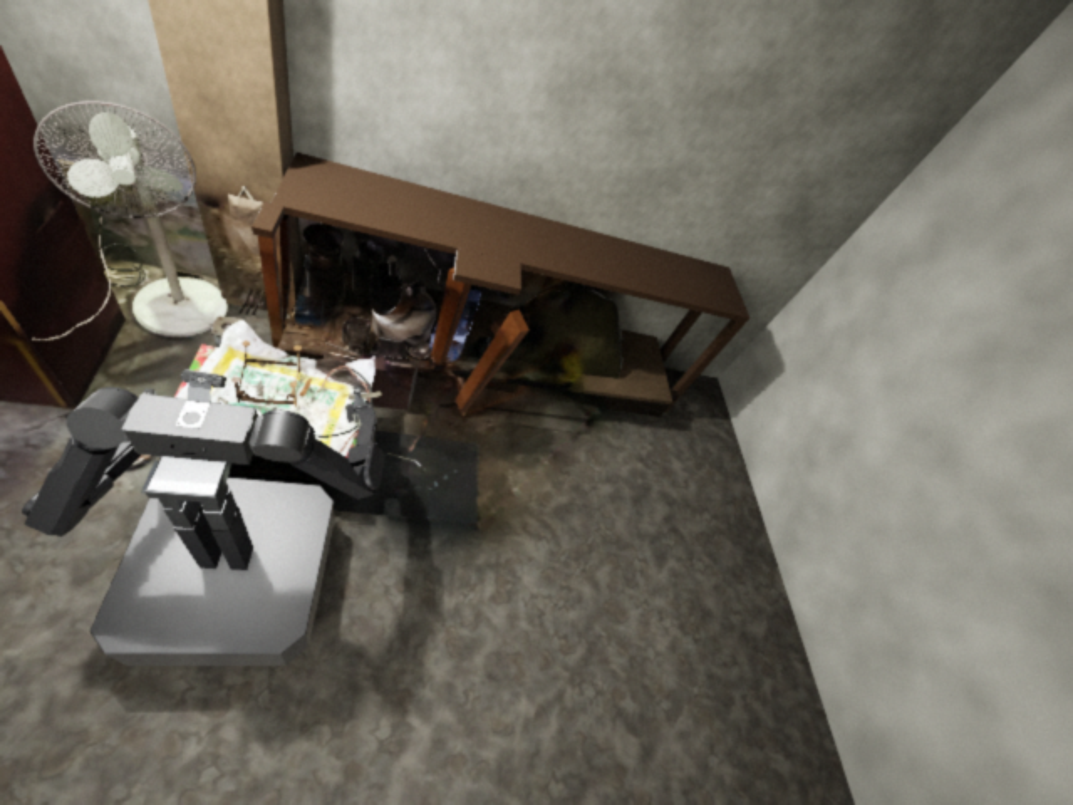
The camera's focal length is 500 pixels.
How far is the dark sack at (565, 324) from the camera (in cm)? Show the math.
True span ≈ 45.9 cm
Endpoints: (565, 285), (565, 371)
Span in pixels = 371 - 285 = 86 px
Depth = focal length · true span / span in pixels = 500 · 45.9 / 86 = 266.9 cm
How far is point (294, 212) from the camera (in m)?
1.95
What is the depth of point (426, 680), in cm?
189.7
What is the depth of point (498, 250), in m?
2.19
